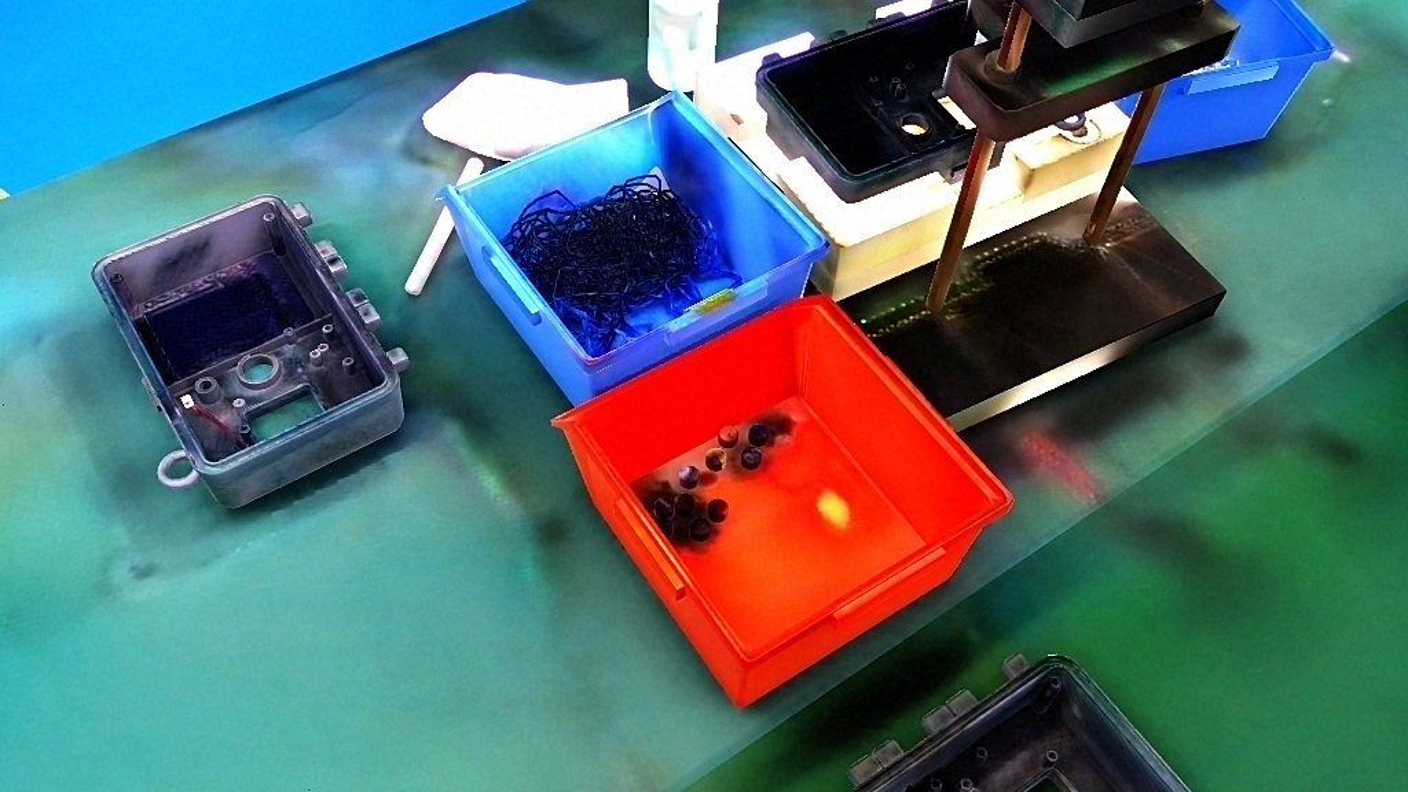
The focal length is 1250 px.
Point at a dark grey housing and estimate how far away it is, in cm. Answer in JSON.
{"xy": [212, 294], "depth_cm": 59.7}
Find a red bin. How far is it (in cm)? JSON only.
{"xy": [860, 472], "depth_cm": 55.5}
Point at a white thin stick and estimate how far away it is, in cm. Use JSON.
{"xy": [443, 223], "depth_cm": 62.5}
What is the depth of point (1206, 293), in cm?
60.4
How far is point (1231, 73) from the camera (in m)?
0.629
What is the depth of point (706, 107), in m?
0.627
